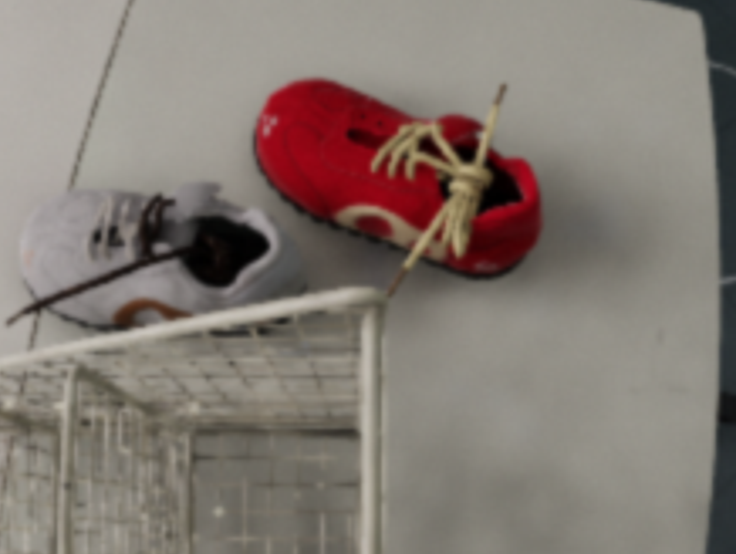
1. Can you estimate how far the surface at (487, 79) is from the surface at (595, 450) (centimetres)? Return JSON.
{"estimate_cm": 23.6}
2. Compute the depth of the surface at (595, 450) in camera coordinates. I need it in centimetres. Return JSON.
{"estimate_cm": 37.5}
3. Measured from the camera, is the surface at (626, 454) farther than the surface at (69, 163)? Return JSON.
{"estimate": false}
